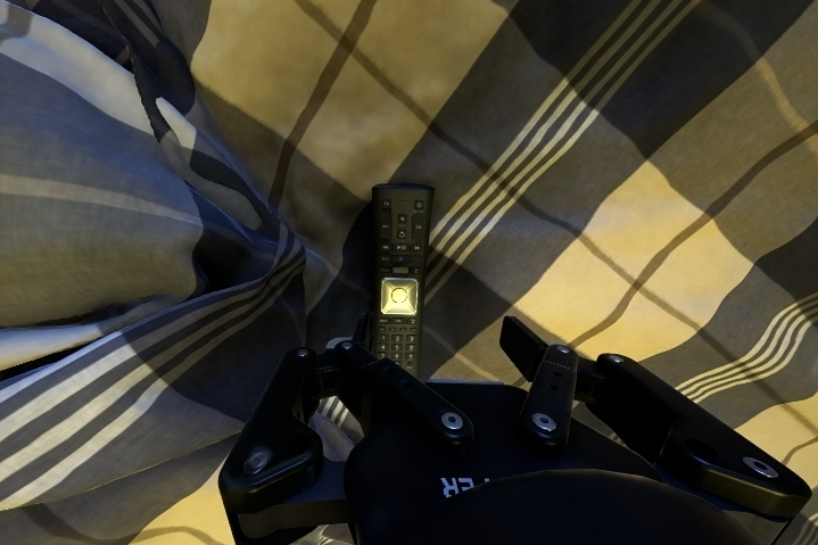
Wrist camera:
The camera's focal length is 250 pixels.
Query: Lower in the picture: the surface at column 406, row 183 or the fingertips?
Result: In the picture, the fingertips appear lower than the surface at column 406, row 183.
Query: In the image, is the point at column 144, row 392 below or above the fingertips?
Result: The point at column 144, row 392 appears below the fingertips in the image.
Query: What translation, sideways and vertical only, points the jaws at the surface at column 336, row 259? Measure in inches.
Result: Go 3.0 inches left and 1.0 inches up.
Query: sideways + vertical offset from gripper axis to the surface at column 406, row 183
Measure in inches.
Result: Move the gripper 0.6 inches left and 3.5 inches up.
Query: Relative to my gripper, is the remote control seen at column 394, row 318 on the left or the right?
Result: Pretty sure it's left.
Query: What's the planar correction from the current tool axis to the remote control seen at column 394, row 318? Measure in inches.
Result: Move 1.0 inches left and 0.9 inches down.
